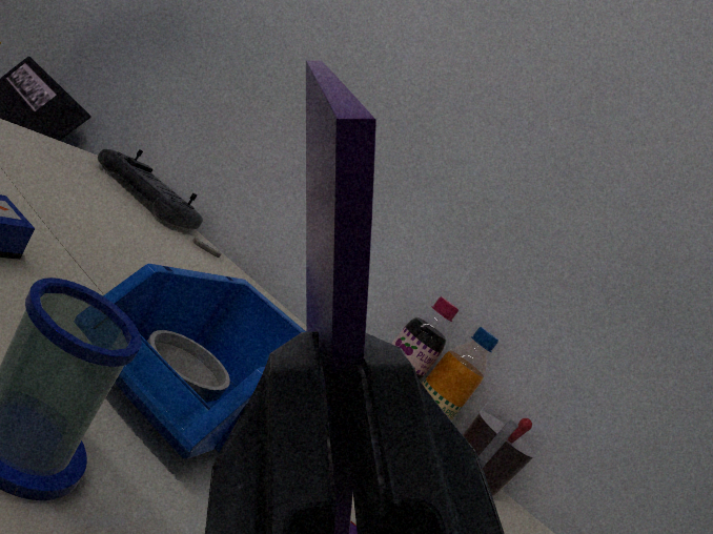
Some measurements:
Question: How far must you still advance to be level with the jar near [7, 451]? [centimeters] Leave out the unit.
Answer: 6.4

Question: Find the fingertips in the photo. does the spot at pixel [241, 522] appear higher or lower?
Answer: lower

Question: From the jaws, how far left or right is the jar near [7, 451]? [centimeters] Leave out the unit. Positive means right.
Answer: -13.8

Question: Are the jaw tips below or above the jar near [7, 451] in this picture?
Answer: above

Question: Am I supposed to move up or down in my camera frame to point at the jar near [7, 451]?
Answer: down

